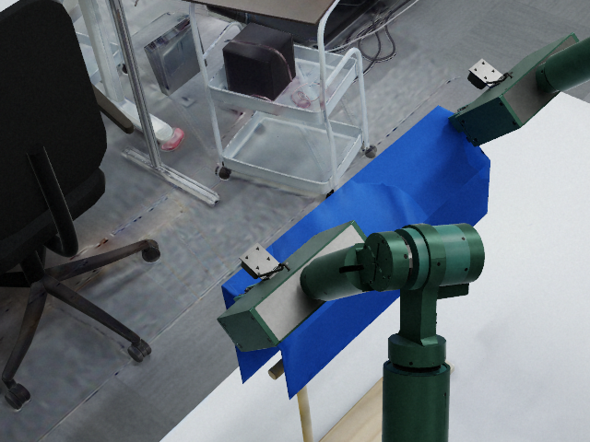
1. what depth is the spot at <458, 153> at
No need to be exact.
1.3 meters
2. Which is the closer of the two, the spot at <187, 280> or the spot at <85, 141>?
The spot at <85, 141>
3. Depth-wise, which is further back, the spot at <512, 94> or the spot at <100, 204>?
The spot at <100, 204>
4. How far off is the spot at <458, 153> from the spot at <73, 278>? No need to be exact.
1.8 meters
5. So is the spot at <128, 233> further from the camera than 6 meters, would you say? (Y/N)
N
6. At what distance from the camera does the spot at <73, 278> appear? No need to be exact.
2.9 meters
